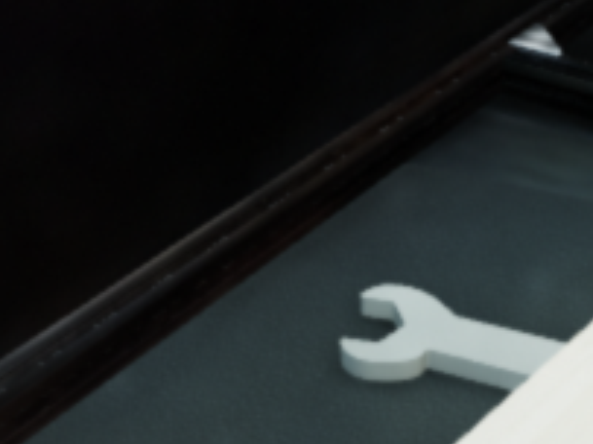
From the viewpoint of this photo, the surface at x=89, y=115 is 14 inches away.
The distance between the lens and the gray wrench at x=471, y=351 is 14 inches.
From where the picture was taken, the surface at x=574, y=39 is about 23 inches away.
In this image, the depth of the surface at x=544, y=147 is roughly 19 inches.
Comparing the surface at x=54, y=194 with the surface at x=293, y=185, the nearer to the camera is the surface at x=54, y=194.
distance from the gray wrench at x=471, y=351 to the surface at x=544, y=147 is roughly 7 inches
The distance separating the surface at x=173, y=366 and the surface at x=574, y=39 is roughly 13 inches.
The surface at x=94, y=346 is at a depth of 14 inches.
